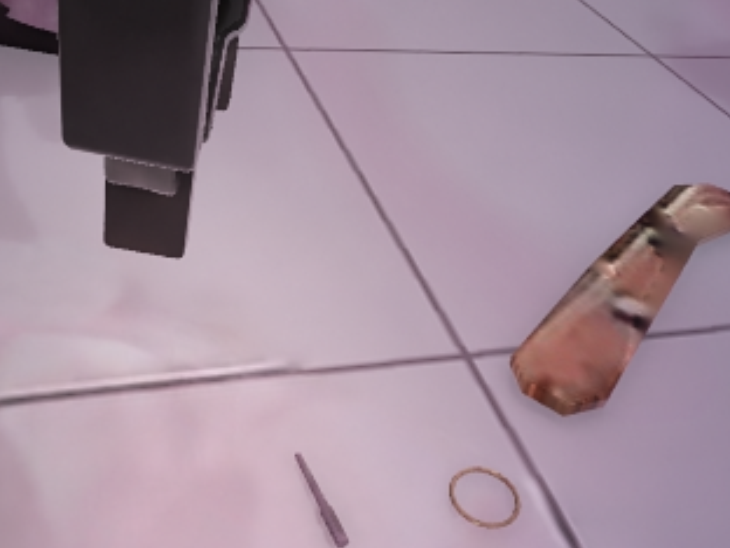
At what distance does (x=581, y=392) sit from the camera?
33.7 centimetres

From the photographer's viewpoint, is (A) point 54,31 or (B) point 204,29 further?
(A) point 54,31

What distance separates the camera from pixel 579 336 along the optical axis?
0.365 m

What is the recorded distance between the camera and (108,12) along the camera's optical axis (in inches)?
5.76

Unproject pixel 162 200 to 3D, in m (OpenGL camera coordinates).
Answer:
(-0.050, 0.018, -0.206)

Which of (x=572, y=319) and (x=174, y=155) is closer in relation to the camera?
(x=174, y=155)

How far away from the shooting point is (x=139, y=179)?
7.41 inches

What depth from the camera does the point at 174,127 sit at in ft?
0.531

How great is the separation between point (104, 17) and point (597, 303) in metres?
0.289

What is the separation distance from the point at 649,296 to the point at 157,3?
309 millimetres

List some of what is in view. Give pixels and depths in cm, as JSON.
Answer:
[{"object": "reddish-brown metal plate", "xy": [565, 368], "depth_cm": 34.6}, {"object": "thin grey tapered rod", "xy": [328, 516], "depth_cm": 27.4}]

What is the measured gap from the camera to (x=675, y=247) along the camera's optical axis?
0.436 metres

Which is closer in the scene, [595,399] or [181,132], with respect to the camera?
[181,132]

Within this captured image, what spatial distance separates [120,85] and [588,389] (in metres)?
0.242

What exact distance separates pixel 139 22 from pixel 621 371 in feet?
0.871

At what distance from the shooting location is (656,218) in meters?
0.456

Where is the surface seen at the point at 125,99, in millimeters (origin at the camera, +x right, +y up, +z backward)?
(-46, 33, -158)

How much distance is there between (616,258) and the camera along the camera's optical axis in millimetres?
418
